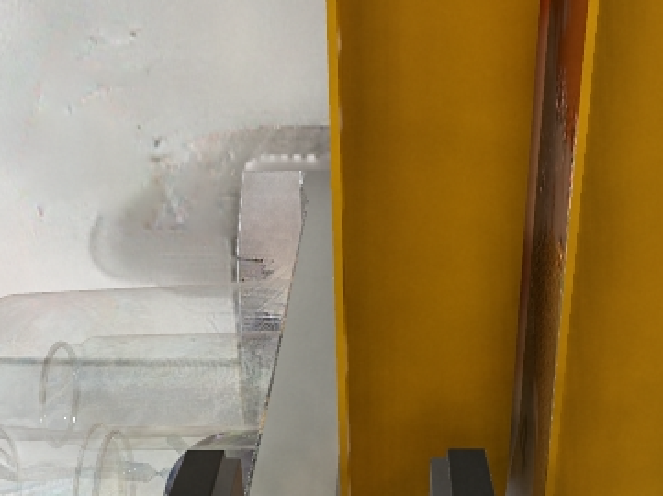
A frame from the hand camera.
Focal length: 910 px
The photo places the clear container at pixel (30, 485) at a depth of 421 mm.
The vector from the surface at (425, 186) to the clear container at pixel (30, 485) has a length of 328 mm.
Measured from the camera, the surface at (643, 111) is 148 mm away.
The straight-line distance between the surface at (491, 372) and the surface at (533, 410) is 11 mm.
The camera is separated from the surface at (533, 410) by 175 mm.
The camera's distance to the surface at (491, 372) comes out to 175 mm.
